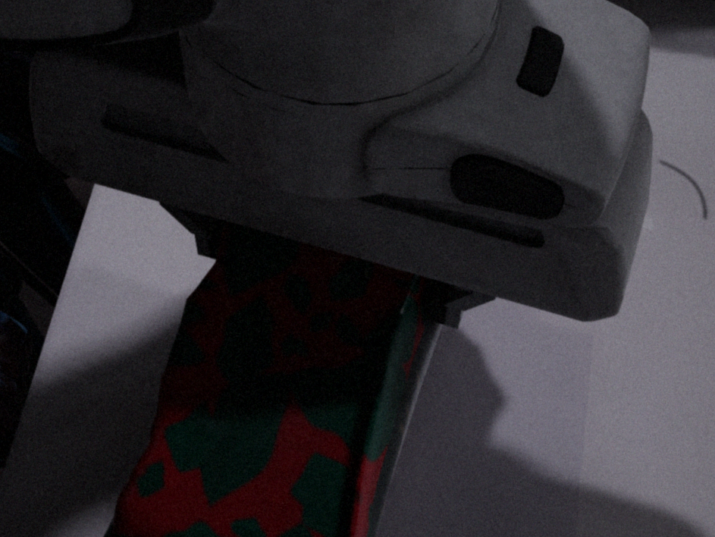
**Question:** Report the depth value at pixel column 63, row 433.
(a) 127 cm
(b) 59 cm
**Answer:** b

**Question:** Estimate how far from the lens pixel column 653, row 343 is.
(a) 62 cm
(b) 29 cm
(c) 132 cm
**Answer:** a

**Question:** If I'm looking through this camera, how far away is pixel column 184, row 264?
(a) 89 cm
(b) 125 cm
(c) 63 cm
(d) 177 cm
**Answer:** c

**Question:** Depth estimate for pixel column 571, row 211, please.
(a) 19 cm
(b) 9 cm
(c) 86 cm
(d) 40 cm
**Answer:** d

